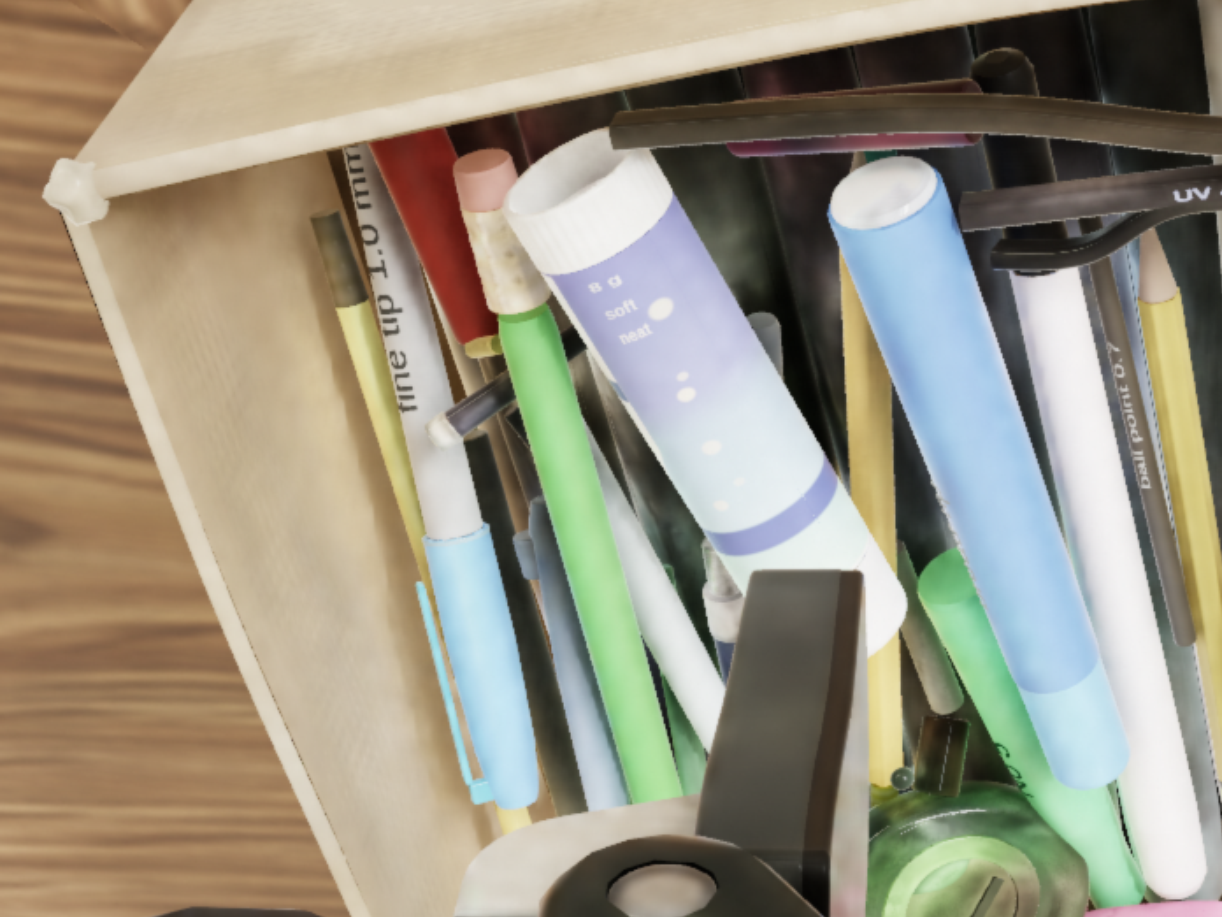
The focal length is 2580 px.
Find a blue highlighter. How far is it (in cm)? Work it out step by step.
Pixel: (1042, 594)
Edge pixels: (918, 443), (1019, 408)
Size in the image = √((1019 - 918)² + (443 - 408)²) = 107 px
Real size ≈ 1.7 cm
Distance from the camera = focal length × real size / size in the image = 2580 × 1.7 / 107 = 41.0 cm
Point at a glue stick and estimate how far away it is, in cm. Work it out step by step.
Pixel: (706, 418)
Edge pixels: (625, 406), (752, 329)
Size in the image = √((752 - 625)² + (406 - 329)²) = 149 px
Real size ≈ 2.3 cm
Distance from the camera = focal length × real size / size in the image = 2580 × 2.3 / 149 = 39.8 cm
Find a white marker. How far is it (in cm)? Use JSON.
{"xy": [1071, 459], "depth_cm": 42.6}
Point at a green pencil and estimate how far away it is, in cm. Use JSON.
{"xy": [527, 285], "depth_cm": 39.9}
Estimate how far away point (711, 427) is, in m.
0.401
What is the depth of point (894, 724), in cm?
47.2
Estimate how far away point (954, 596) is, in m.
0.446
